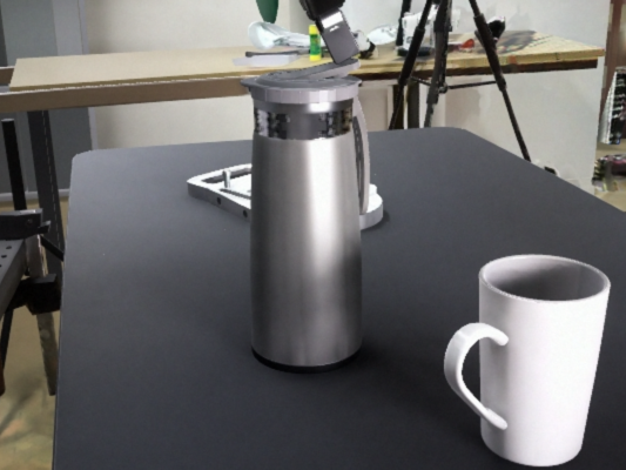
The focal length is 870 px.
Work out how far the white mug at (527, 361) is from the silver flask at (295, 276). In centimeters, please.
roughly 20.4 centimeters
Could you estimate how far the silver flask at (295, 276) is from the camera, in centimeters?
roughly 69.0 centimeters
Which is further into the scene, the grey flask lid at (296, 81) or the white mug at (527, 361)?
the grey flask lid
